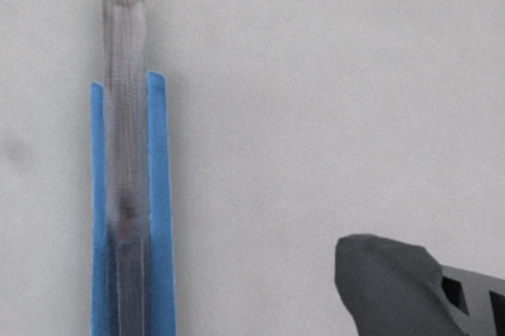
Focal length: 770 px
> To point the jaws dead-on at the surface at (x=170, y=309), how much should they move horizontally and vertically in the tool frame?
Right 0.004 m and down 0.033 m.
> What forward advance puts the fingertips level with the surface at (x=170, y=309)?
About 0.052 m.
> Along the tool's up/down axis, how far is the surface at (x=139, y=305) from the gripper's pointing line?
Down 0.031 m.
